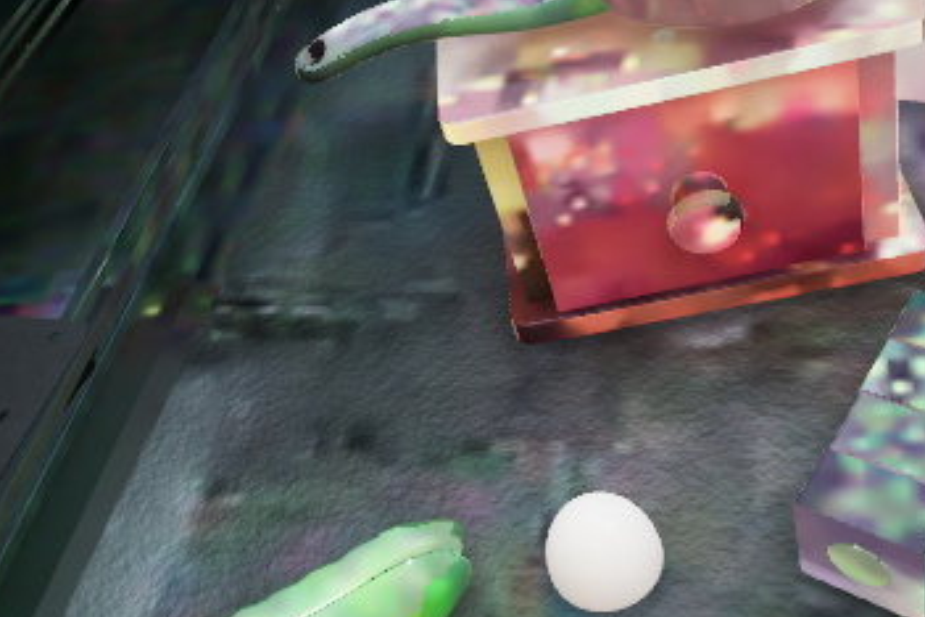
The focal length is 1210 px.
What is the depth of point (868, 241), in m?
0.430
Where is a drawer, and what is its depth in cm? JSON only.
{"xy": [776, 162], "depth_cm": 40.0}
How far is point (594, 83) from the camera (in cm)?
37.7
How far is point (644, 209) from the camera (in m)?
0.412
